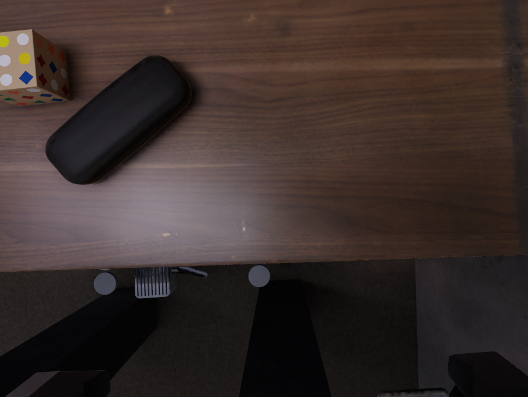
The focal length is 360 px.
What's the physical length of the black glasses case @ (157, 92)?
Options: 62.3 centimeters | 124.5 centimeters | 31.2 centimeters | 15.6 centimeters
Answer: 15.6 centimeters
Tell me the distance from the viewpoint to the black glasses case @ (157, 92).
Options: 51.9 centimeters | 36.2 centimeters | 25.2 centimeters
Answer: 36.2 centimeters
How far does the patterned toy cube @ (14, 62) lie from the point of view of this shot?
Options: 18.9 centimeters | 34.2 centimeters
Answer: 34.2 centimeters
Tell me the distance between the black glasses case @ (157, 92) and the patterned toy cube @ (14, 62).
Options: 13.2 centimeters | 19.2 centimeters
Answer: 13.2 centimeters
